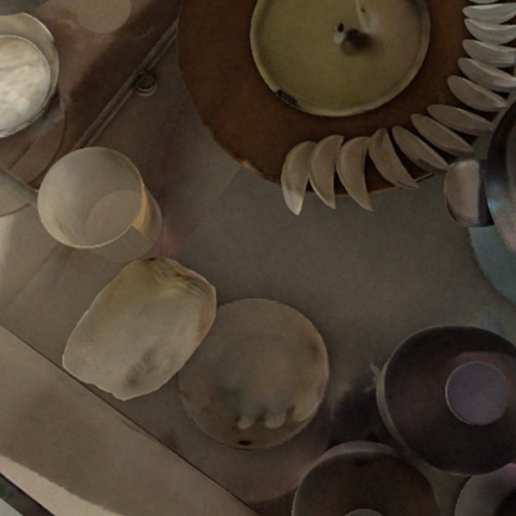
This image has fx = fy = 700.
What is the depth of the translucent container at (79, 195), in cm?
81.8
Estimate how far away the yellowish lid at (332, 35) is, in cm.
80.2
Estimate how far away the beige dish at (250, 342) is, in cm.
78.1
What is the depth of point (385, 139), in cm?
76.3
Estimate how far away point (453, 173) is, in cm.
71.4
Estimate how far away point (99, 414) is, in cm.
75.6
